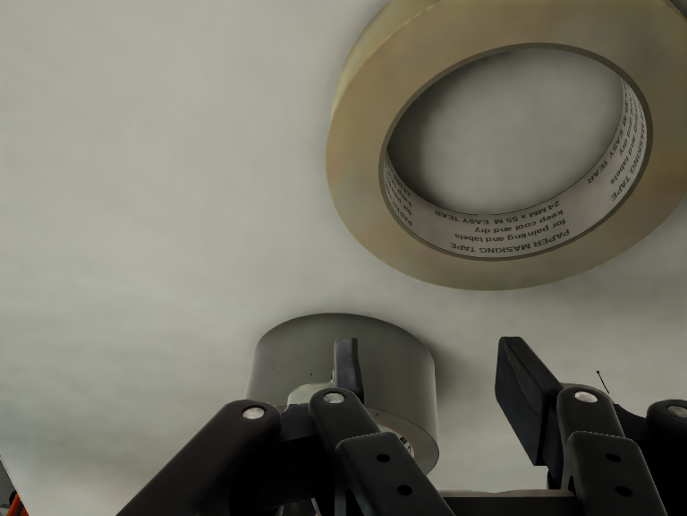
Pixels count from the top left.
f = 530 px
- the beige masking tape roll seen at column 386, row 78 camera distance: 14.6 cm
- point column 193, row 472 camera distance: 9.6 cm
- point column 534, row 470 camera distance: 37.8 cm
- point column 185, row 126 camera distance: 19.1 cm
